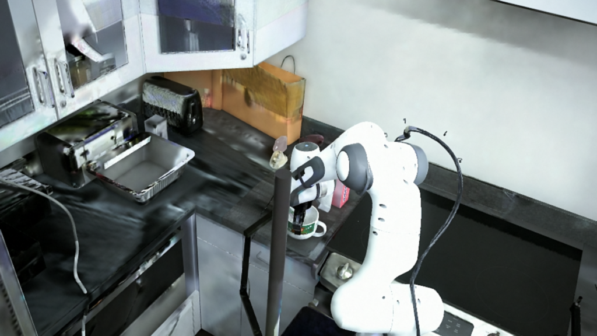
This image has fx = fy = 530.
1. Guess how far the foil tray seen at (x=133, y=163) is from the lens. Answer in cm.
About 213 cm
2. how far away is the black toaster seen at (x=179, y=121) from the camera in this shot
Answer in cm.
About 229 cm
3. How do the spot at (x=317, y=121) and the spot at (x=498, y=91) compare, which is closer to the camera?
The spot at (x=498, y=91)
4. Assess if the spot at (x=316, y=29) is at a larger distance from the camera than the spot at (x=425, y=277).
Yes
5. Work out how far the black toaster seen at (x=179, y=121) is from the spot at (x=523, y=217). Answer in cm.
About 146 cm
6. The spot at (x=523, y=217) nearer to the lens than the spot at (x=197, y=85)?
Yes
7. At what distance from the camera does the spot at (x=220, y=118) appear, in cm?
About 247 cm
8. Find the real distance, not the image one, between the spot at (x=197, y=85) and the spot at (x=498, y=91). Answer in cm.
About 132 cm
